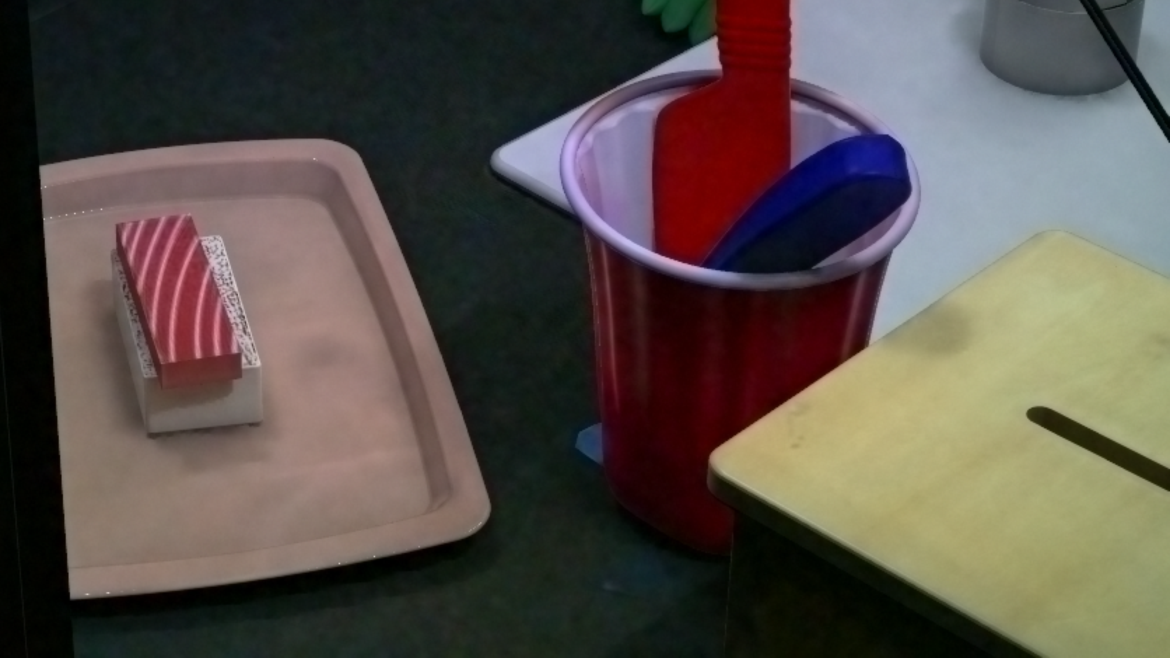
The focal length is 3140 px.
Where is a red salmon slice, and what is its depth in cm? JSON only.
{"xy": [191, 304], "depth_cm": 95.6}
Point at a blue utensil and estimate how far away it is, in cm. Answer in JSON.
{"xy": [832, 185], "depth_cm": 79.8}
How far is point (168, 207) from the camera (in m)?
1.06
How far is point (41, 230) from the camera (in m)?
0.64
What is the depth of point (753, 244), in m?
0.82
